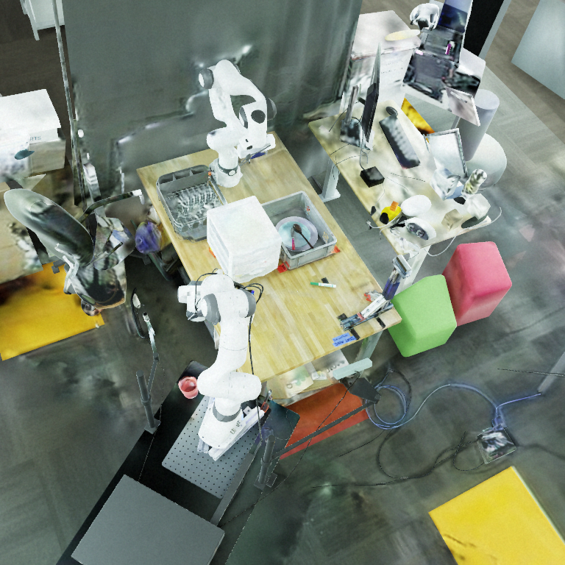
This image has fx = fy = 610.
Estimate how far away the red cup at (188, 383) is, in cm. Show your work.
Real span ≈ 11.1 cm
Opposite edges: (188, 375), (188, 398)
Span in the image = 398 - 375 = 23 px
Depth = focal length * real span / span in the image = 610 * 11.1 / 23 = 294.4 cm
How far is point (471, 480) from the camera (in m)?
3.50
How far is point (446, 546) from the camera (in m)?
3.29
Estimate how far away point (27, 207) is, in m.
3.11
